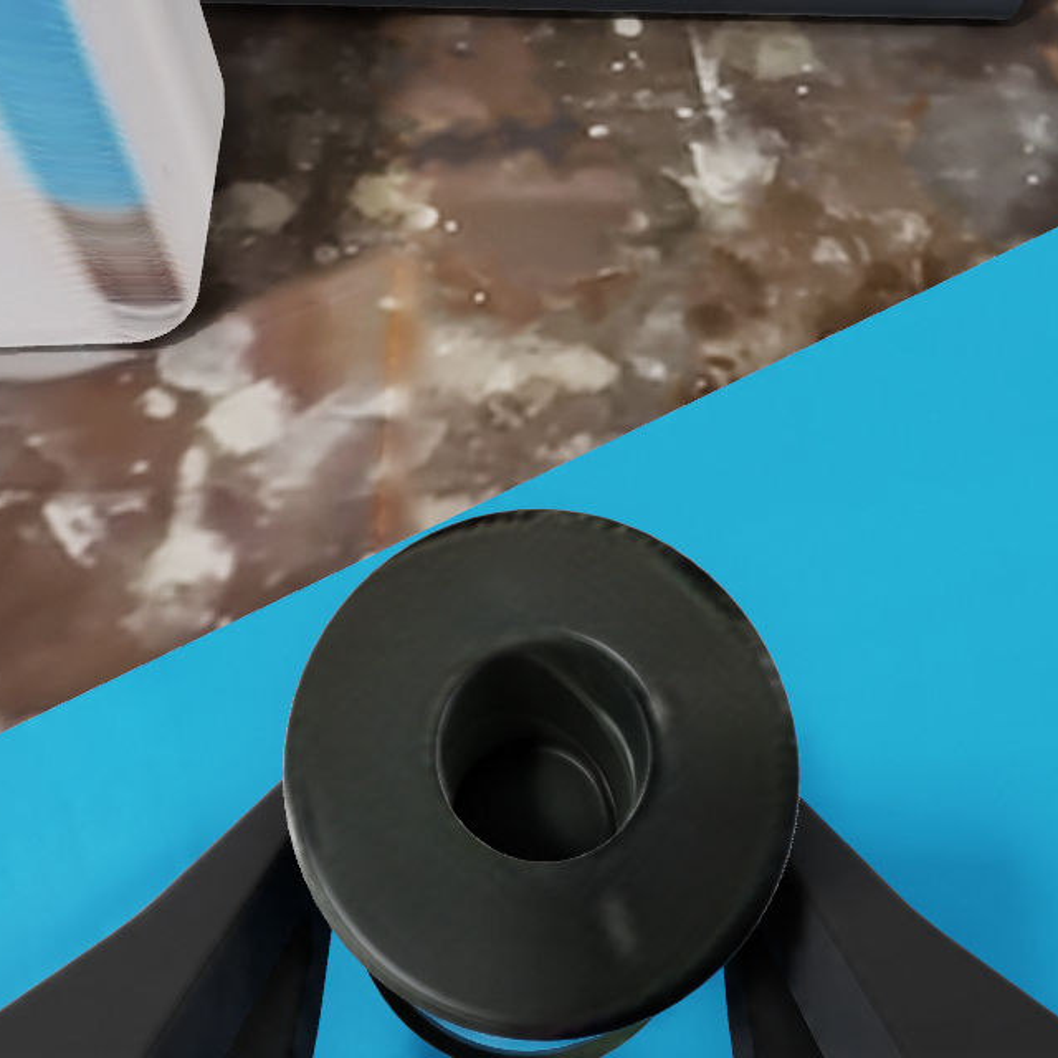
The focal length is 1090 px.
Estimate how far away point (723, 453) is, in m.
0.190
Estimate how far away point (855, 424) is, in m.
0.193
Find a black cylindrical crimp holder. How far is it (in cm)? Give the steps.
Location: (562, 881)
Opposite edges: (383, 563), (699, 987)
Size in pixels = √((699 − 383)² + (987 − 563)²) = 529 px
Physical size ≈ 3.8 cm
Distance = focal length × physical size / size in pixels = 1090 × 3.8 / 529 = 7.8 cm
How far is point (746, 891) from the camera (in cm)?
7.6
